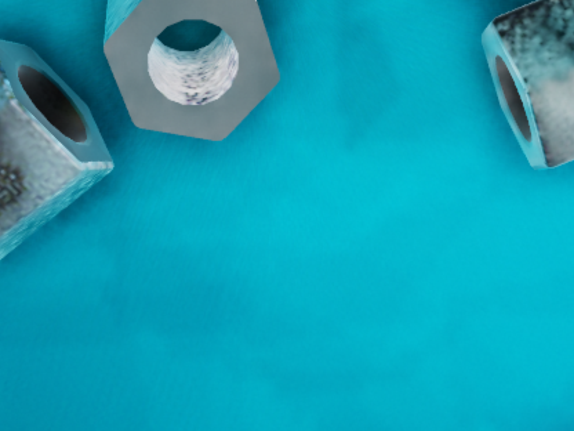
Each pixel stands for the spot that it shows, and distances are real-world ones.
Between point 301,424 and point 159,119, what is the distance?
6.8 centimetres

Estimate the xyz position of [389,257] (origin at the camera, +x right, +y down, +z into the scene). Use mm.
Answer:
(15, 6, 147)

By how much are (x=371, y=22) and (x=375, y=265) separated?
0.123 ft

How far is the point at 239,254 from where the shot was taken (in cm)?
14.3

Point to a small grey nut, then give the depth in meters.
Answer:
[238, 58], 0.109 meters

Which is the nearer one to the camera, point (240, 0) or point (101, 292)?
point (240, 0)

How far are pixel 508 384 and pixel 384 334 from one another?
0.080 ft

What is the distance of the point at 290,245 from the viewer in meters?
0.143

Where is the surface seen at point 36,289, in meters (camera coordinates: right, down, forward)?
(-0.036, 0.011, 0.141)

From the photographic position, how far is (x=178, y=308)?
146 mm

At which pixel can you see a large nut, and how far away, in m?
(18, 163), 0.112 m

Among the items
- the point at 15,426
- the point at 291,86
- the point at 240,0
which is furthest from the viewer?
the point at 15,426

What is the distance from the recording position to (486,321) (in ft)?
0.508

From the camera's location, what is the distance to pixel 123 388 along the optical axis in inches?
5.97

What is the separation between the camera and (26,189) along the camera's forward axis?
11.3 centimetres

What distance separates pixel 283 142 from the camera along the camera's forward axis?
13.5cm

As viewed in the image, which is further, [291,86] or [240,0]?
[291,86]

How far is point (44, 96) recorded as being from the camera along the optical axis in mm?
124

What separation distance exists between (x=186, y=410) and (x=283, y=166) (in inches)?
1.75
